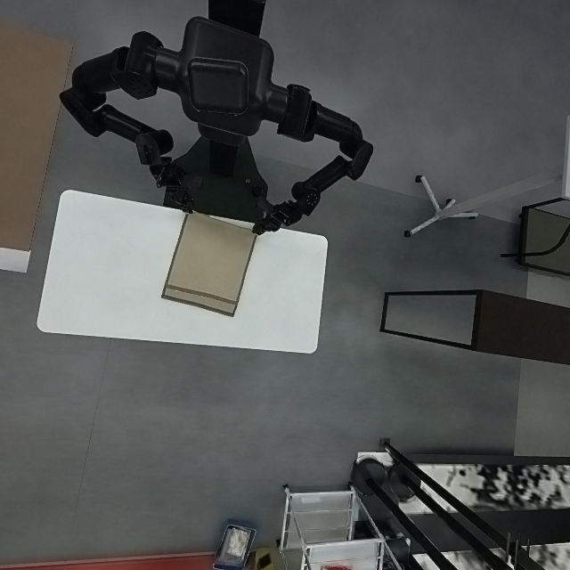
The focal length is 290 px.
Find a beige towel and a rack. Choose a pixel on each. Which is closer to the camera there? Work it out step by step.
Beige towel: pixel (198, 280), depth ≈ 133.5 cm
Rack: pixel (303, 541), depth ≈ 175.9 cm
Depths: 133.5 < 175.9
Answer: beige towel
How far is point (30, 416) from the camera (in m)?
1.815
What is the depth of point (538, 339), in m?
1.665
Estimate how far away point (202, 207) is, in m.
1.811
